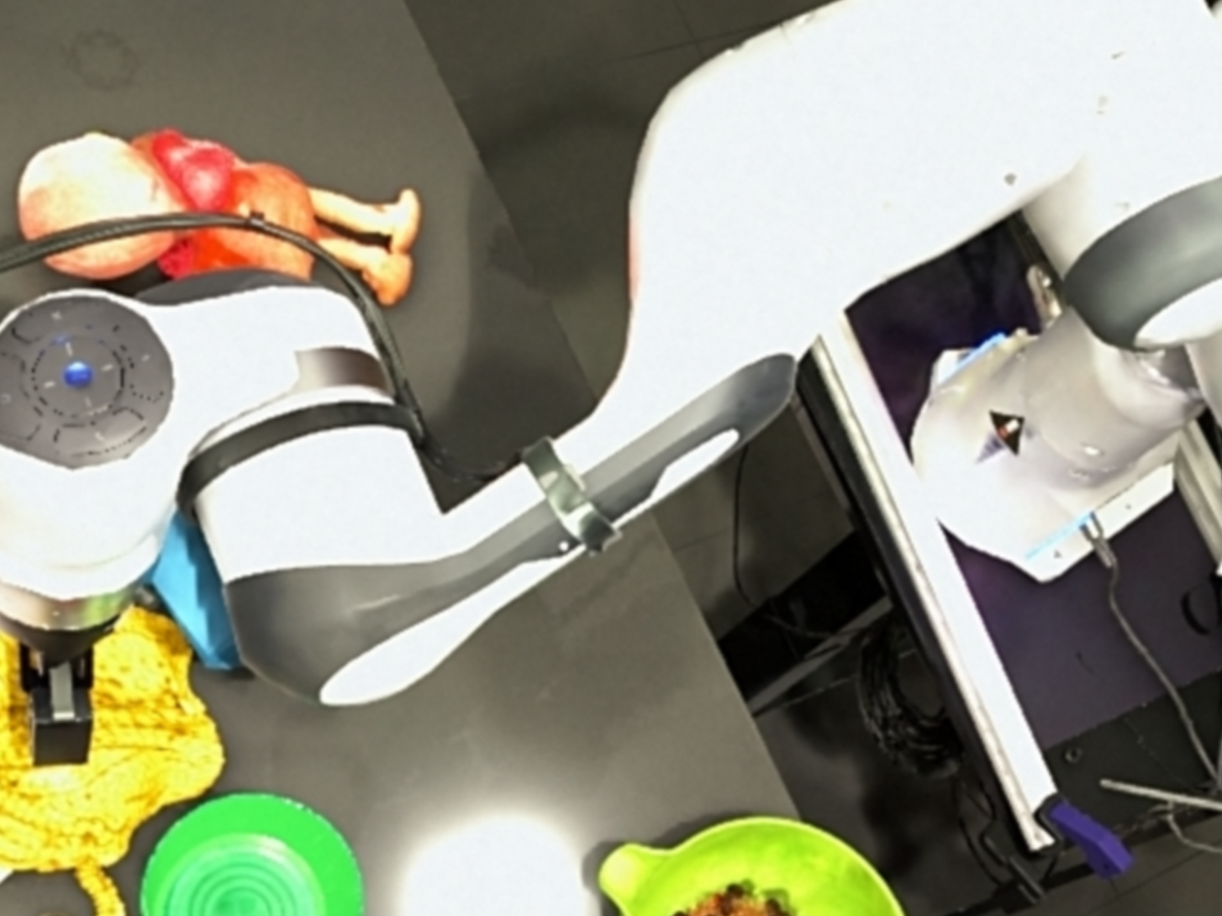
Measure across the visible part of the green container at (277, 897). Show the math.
True span ≈ 11.9 cm
Edge pixels: (141, 901), (362, 901)
Apparent span = 362 - 141 = 221 px
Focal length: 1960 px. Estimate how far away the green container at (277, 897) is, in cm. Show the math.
Distance = focal length * true span / apparent span = 1960 * 11.9 / 221 = 105.5 cm
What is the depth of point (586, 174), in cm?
240.7
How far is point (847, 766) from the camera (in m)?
2.343
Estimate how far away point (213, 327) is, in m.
0.775
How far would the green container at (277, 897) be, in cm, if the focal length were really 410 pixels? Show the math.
Distance = focal length * true span / apparent span = 410 * 11.9 / 221 = 22.1 cm
